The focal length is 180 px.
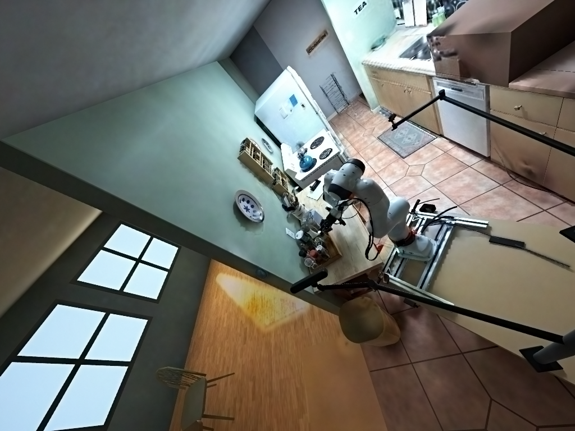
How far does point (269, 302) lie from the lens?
2819 millimetres

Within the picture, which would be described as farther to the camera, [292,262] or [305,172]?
[305,172]

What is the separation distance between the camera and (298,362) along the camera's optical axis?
206.8 cm

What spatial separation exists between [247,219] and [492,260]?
4.367 feet

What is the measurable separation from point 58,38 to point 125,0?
0.767 ft

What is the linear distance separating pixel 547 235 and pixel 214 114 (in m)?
2.269

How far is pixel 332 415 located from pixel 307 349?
548 mm

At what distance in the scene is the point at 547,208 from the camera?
1.449 metres

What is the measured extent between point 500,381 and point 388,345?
66.9 cm

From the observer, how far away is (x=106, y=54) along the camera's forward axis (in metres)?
0.616

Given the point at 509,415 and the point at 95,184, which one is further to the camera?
the point at 509,415

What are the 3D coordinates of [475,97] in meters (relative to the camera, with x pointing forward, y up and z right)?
(1.509, 0.978, 1.566)

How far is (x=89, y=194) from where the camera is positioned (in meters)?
0.631

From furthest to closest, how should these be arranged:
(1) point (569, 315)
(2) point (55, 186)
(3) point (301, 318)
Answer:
(3) point (301, 318)
(1) point (569, 315)
(2) point (55, 186)

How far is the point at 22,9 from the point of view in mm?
342

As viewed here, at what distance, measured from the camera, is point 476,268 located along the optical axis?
0.927 meters

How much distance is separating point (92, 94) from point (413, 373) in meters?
2.583

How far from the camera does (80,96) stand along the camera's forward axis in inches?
25.74

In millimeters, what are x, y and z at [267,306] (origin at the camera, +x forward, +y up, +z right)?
(2806, -1402, -308)

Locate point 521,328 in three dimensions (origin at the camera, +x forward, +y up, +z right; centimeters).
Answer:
(44.4, -27.7, 57.2)

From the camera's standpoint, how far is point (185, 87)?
149.2 centimetres

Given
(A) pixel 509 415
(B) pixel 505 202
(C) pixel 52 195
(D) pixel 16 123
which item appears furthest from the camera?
(B) pixel 505 202
